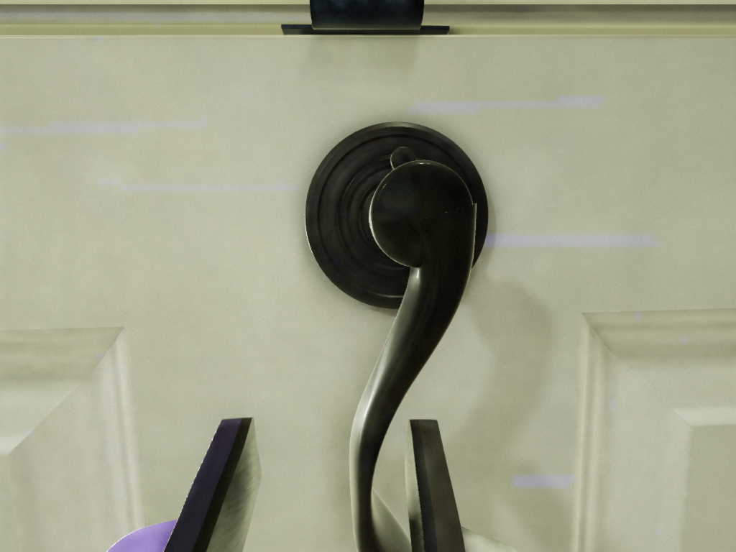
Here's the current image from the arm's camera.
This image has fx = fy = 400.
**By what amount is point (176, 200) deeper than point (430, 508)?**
6.6 cm

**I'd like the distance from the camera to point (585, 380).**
16.2 cm

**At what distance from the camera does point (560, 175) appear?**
14.7 cm

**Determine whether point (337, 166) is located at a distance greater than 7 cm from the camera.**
yes

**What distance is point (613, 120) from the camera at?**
14.6 cm

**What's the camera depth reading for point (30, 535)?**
15.8 cm

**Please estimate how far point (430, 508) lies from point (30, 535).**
17.6 cm

